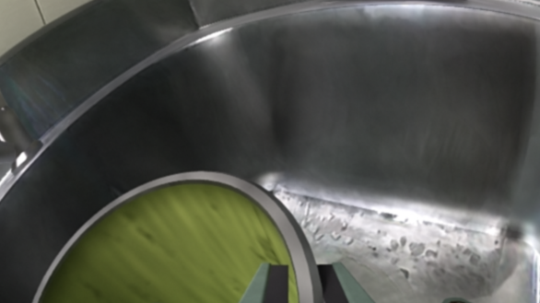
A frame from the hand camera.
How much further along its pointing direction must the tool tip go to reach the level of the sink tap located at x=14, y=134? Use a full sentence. Only counting the approach direction, the sink tap located at x=14, y=134 is forward of the fingertip plane by 4.3 centimeters.
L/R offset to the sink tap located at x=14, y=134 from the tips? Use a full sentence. To be in line with the sink tap located at x=14, y=134, the fingertips should slide 27.5 centimeters to the left.
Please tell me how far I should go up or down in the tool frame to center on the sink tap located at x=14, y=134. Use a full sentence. In the gripper's own frame, the vertical correction needed to align with the sink tap located at x=14, y=134 is 9.1 centimeters up.
